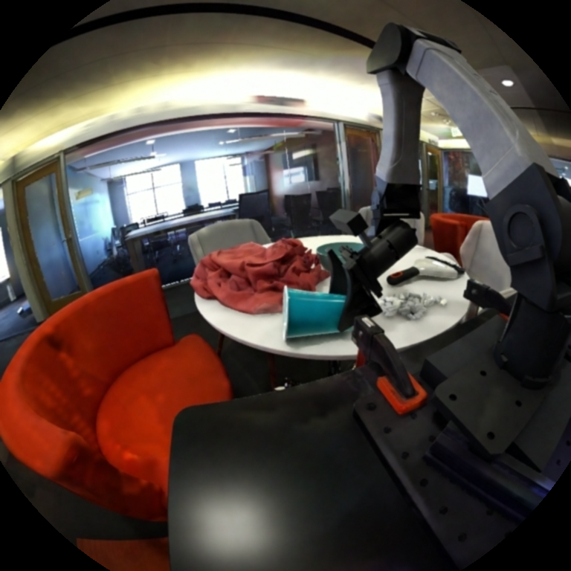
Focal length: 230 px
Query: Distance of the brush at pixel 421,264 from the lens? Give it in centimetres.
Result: Maybe 59 cm.
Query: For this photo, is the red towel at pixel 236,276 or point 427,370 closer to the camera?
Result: Point 427,370 is nearer.
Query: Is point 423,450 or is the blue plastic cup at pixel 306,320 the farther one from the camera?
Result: The blue plastic cup at pixel 306,320, by depth.
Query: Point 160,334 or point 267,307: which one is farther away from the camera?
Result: Point 160,334 is more distant.
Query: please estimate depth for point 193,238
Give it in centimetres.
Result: Maybe 122 cm.
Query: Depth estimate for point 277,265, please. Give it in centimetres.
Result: It's roughly 55 cm from the lens.
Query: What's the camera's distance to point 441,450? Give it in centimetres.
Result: Roughly 9 cm from the viewpoint.
